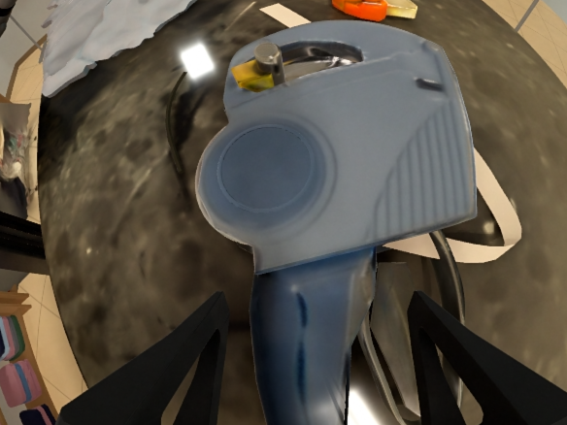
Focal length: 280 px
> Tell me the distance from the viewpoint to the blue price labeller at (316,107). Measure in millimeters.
Around 125 millimeters.
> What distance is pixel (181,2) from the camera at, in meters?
Close to 0.23 meters.
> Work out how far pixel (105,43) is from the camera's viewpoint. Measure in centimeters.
It's roughly 23 centimeters from the lens.
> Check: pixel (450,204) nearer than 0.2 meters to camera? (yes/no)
yes
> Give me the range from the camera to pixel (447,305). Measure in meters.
0.12 meters, roughly.
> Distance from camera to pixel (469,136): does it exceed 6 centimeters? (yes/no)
yes
